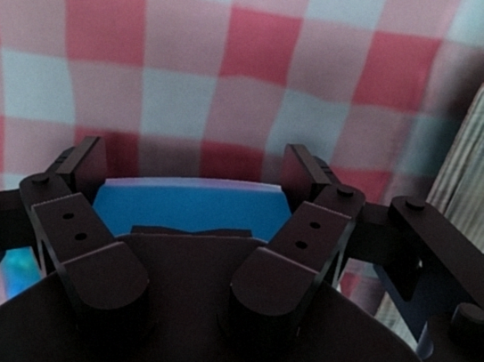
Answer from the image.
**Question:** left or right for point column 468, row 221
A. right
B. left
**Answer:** A

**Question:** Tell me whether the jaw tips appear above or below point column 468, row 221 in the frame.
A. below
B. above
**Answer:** B

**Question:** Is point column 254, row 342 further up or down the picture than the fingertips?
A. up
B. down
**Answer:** B

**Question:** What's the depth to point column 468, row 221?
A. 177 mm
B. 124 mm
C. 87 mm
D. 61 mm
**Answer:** A

